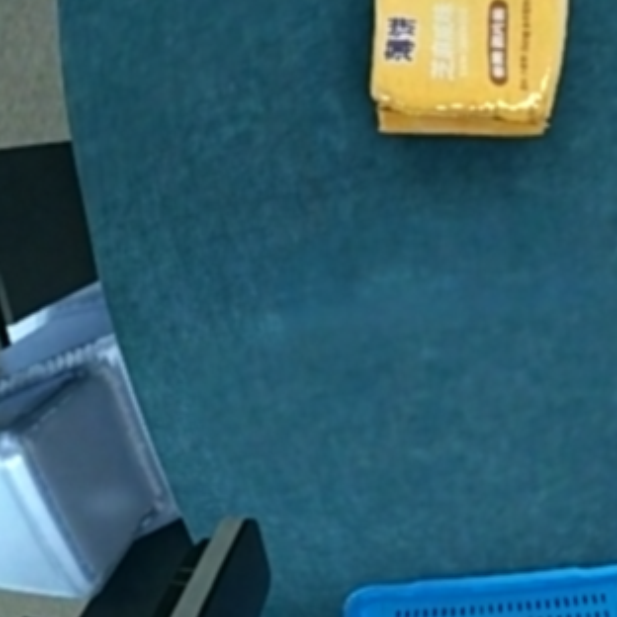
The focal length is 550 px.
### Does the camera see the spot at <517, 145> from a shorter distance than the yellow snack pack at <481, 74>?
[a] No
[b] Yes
a

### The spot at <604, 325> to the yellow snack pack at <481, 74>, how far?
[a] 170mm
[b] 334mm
a

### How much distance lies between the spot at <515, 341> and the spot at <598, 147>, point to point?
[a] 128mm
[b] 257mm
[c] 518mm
a

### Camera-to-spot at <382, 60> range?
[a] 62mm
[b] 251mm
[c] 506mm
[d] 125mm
b

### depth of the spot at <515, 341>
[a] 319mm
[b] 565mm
a

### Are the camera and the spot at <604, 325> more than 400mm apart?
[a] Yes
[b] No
b

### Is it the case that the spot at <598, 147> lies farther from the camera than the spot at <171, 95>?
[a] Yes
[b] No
b

